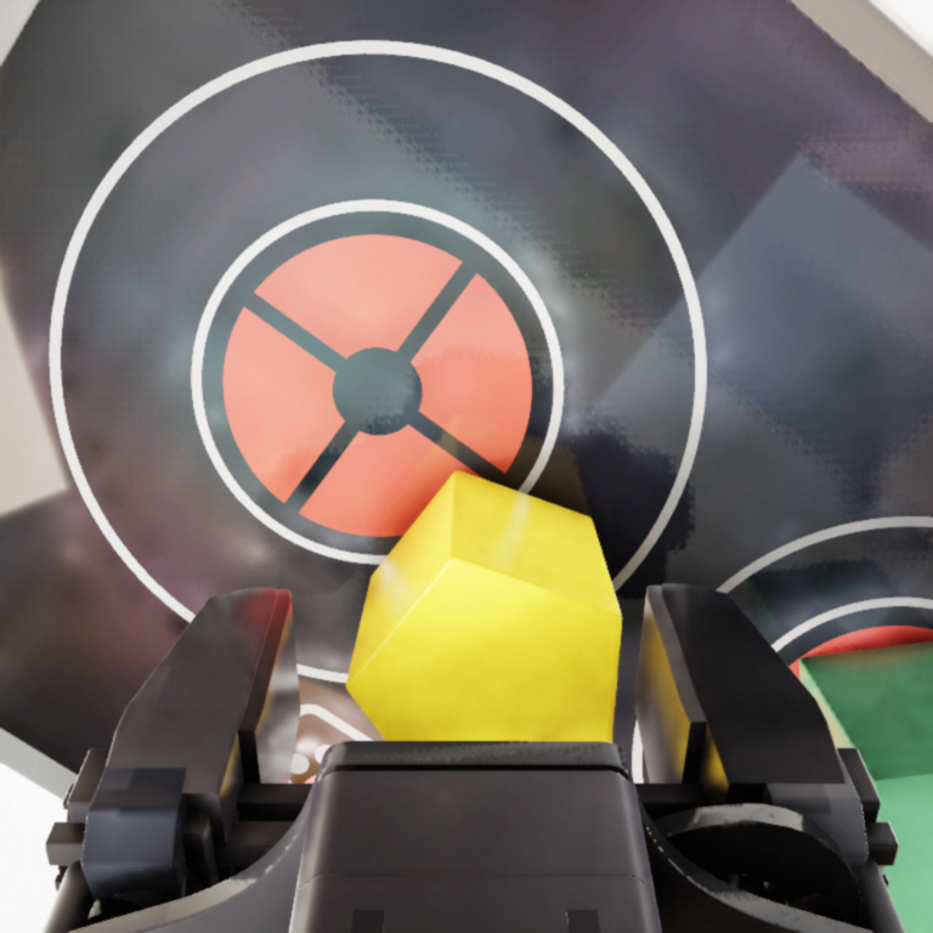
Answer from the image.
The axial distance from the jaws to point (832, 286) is 1.2 inches.
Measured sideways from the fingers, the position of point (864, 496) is 2.6 inches to the right.
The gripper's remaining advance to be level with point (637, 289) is 1.2 inches.
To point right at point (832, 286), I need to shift 2.3 inches to the right and 1.8 inches up.
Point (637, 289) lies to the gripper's right.
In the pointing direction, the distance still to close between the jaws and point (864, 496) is 0.9 inches.
